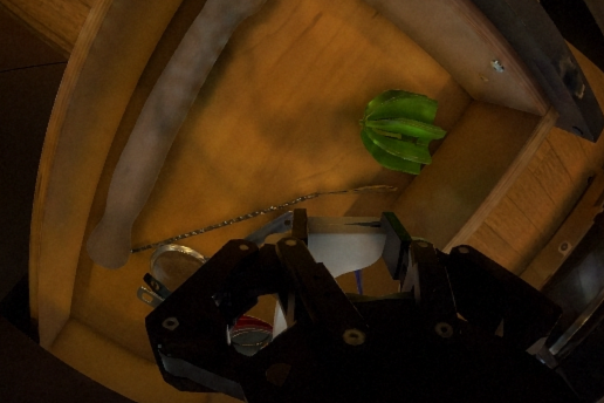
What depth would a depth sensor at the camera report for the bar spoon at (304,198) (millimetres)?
253mm
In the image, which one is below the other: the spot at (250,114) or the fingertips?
The fingertips
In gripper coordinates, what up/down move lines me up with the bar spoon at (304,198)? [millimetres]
Down by 16mm
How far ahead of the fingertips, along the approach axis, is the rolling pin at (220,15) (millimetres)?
39mm
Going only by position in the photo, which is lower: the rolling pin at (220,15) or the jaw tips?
The jaw tips
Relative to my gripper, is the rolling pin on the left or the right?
Left
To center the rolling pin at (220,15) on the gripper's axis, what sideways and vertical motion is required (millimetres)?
Left by 73mm, up by 124mm
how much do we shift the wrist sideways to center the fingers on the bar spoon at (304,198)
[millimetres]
Left by 18mm
